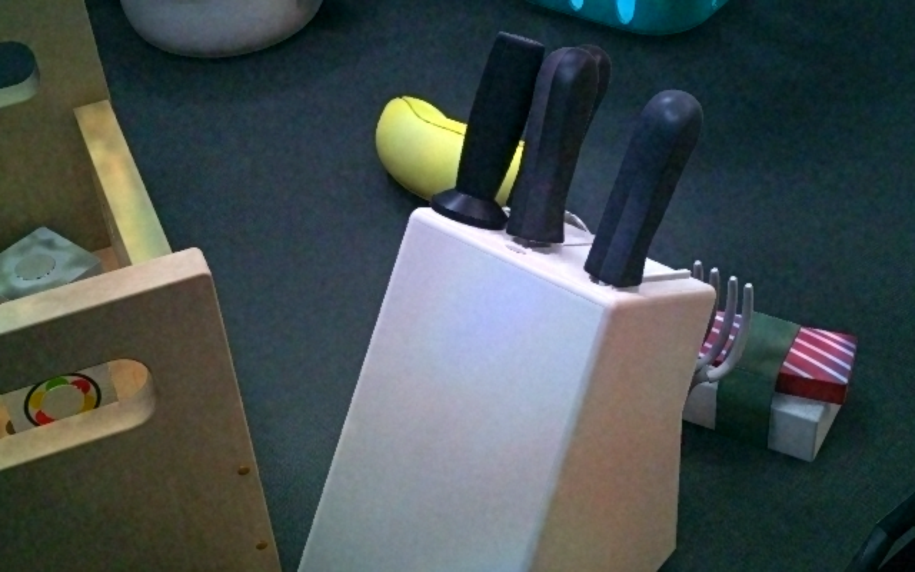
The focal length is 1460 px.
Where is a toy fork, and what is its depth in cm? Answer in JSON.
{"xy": [705, 366], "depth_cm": 44.1}
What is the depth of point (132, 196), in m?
0.521
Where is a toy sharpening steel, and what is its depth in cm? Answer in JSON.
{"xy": [499, 122], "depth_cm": 40.3}
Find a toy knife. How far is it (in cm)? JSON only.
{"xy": [618, 259], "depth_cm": 38.2}
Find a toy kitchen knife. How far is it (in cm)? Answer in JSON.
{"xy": [561, 93], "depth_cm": 39.5}
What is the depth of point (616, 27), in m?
0.731
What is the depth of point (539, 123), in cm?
39.9
